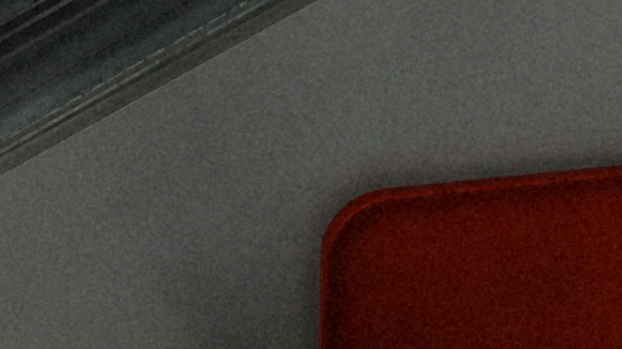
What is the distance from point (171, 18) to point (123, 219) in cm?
6.7

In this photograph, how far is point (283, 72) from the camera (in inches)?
7.36

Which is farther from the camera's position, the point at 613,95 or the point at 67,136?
the point at 613,95

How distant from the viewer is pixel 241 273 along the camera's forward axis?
21.3cm

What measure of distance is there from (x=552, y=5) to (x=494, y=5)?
0.021m

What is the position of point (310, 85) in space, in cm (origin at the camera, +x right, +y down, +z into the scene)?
(0.0, -2.8, 19.1)

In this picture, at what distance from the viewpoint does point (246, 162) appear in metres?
0.196

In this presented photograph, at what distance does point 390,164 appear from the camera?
20.9 centimetres

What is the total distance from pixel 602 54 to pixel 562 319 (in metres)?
0.114

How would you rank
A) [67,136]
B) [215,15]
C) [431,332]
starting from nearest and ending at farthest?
1. [67,136]
2. [215,15]
3. [431,332]

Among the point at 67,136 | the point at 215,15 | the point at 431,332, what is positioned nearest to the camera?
the point at 67,136

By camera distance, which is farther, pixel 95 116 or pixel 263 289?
pixel 263 289

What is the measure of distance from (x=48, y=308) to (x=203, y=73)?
0.095 metres

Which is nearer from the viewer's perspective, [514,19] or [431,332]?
[514,19]

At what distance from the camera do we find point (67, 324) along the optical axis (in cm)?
20.5

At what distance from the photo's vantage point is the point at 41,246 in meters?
0.191

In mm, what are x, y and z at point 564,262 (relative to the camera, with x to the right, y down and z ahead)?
(102, 35, 246)

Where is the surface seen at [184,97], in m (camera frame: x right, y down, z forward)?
(-0.038, -0.023, 0.183)

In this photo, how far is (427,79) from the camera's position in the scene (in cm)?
19.9

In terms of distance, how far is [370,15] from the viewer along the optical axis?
0.186 metres

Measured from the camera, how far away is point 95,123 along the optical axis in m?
0.180

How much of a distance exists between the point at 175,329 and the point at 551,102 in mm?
155

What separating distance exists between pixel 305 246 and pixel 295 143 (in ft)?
0.129
